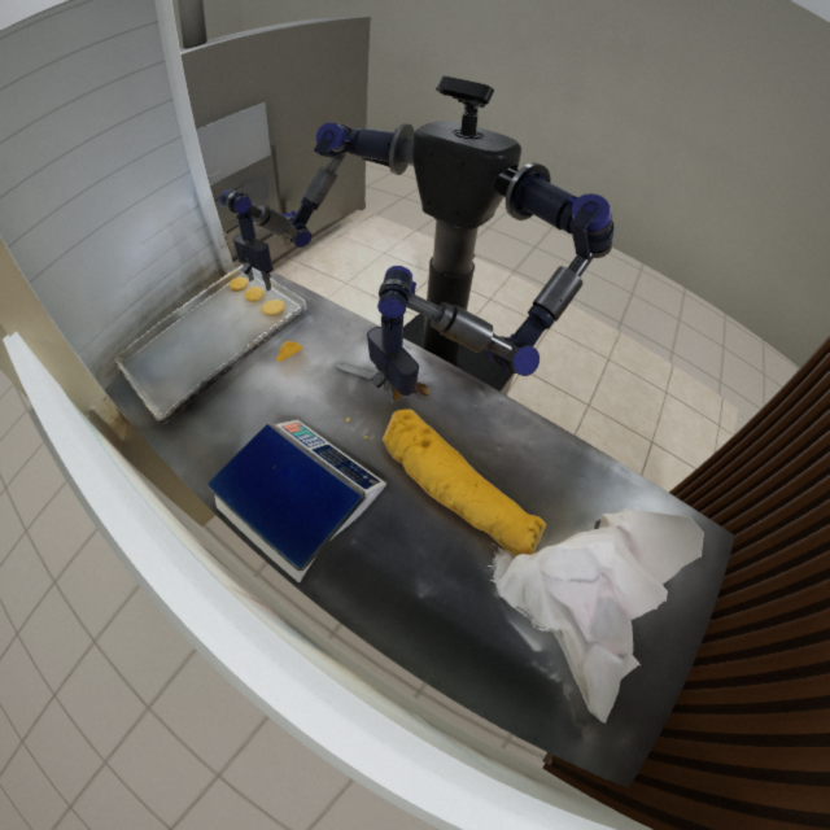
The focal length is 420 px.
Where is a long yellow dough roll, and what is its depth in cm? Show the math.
Pixel: (442, 459)
Opposite edges: (387, 425), (535, 549)
Span in pixels = √((535 - 387)² + (549 - 425)²) = 193 px
Actual span ≈ 49.2 cm
Distance = focal length × actual span / span in pixels = 420 × 49.2 / 193 = 107.1 cm
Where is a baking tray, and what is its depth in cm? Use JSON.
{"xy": [164, 365], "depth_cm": 123.3}
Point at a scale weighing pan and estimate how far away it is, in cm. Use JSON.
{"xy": [285, 515], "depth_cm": 90.2}
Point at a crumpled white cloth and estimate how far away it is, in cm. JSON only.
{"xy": [594, 621], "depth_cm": 81.6}
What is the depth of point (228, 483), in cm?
93.7
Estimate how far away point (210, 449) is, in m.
1.110
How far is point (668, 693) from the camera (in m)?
0.768
